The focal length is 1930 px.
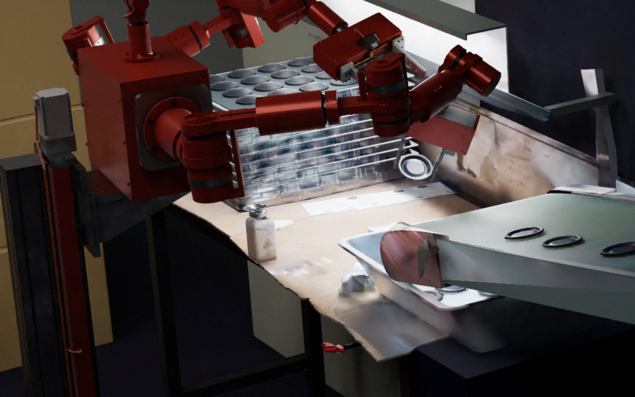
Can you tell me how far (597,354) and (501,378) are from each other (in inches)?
8.22

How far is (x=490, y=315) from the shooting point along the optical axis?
3417mm

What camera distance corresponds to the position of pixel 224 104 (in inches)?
167.53

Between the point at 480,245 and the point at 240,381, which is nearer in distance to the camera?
the point at 480,245

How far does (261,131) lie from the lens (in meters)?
3.269

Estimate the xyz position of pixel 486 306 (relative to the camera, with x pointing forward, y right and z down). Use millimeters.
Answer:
(3403, 297, 189)

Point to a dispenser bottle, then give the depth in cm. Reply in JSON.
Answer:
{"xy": [256, 233], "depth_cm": 394.6}

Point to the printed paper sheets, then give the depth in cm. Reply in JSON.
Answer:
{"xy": [382, 196], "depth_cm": 431.6}

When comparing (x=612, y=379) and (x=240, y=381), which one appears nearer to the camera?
(x=612, y=379)

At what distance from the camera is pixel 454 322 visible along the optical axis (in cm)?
341.8

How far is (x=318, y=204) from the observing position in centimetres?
429.8

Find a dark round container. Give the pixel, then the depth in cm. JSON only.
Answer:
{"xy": [423, 170], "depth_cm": 371.5}

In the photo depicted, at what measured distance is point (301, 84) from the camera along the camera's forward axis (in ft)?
14.311

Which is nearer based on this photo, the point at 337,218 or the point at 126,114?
the point at 126,114

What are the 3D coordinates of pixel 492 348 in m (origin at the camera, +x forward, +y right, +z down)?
(3.452, 0.312, 0.267)

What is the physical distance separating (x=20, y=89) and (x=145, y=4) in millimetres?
1776

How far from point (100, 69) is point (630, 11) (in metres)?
0.983

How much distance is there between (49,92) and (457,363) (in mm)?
904

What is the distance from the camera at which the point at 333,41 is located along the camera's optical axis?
12.288 ft

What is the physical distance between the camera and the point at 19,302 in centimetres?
365.6
